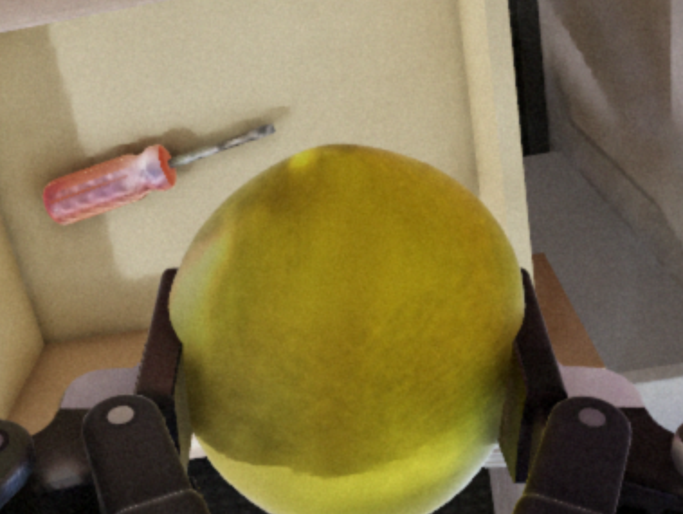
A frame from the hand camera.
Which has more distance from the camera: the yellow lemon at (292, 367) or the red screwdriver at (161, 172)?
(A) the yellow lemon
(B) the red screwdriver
(B) the red screwdriver
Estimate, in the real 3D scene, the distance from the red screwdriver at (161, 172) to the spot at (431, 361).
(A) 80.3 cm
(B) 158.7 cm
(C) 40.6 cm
(C) 40.6 cm
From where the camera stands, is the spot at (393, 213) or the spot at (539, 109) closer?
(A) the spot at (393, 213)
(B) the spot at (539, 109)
(A) the spot at (393, 213)
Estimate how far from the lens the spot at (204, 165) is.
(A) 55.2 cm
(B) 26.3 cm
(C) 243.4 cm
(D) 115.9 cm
(A) 55.2 cm
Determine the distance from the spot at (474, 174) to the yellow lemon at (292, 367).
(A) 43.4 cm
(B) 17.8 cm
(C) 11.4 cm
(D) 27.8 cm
(A) 43.4 cm
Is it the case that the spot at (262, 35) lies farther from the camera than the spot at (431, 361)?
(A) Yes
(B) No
(A) Yes
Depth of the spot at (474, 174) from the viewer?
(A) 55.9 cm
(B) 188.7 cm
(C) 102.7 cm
(A) 55.9 cm
